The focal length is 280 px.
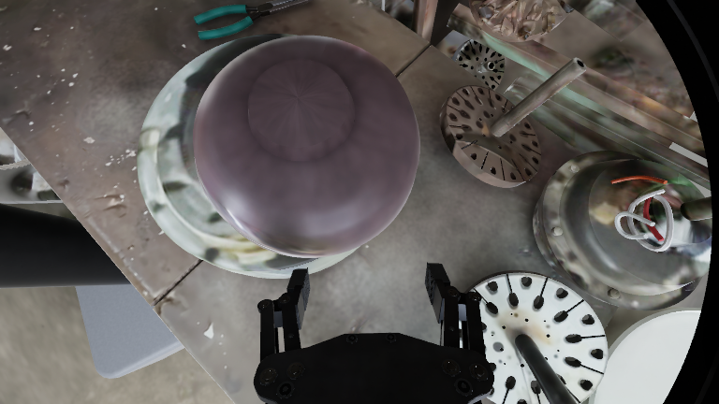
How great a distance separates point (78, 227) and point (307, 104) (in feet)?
2.026

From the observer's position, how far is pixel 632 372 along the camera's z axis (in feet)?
0.984

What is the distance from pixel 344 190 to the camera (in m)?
0.187

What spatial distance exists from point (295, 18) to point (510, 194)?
39.5 cm

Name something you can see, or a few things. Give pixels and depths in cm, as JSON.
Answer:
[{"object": "motor housing", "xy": [601, 222], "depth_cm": 26.0}, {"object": "purple rounded shell", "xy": [286, 125], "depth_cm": 17.5}, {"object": "needle nose pliers", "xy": [286, 5], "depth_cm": 41.9}, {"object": "brown slotted disc", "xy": [508, 157], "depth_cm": 32.6}]

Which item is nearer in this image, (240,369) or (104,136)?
(240,369)

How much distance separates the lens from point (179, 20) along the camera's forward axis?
1.380 ft

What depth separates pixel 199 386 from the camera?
1022 millimetres

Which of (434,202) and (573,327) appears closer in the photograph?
(573,327)

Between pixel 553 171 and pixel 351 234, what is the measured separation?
307 mm

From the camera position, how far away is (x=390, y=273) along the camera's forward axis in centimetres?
32.8

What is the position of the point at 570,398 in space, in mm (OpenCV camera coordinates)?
(138, 129, 186)

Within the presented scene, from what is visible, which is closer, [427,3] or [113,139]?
[113,139]

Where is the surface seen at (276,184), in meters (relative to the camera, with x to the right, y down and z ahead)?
(-0.054, -0.011, 0.184)

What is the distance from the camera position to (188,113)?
28.7 centimetres

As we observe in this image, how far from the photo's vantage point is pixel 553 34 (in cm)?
57.4

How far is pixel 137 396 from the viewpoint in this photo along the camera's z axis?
101.1cm

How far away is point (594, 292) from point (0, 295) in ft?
5.994
